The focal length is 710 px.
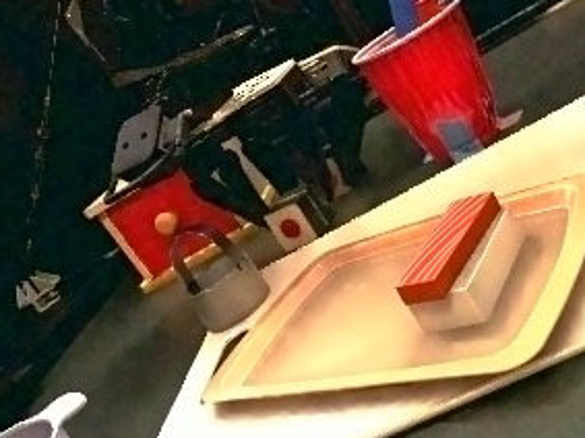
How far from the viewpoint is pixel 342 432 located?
322 millimetres

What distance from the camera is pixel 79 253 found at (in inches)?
41.26

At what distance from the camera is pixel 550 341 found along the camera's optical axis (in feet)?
0.948

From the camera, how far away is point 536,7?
80.5 centimetres

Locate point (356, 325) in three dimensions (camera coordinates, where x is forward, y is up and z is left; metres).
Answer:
(0.395, -0.058, -0.036)

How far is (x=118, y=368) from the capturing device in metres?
0.608

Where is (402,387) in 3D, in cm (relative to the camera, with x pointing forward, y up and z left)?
(32.4, -7.5, -5.0)

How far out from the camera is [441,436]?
28.9cm

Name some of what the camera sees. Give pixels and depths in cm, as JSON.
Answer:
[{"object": "blue utensil", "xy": [402, 1], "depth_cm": 59.2}, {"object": "shallow tray", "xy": [331, 302], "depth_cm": 44.1}, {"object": "red plastic cup", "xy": [435, 102], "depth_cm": 54.3}, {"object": "grey cylinder", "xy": [224, 296], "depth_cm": 51.0}]

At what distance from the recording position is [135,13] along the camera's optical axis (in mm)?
520

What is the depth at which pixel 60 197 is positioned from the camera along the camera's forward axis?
1.017 meters
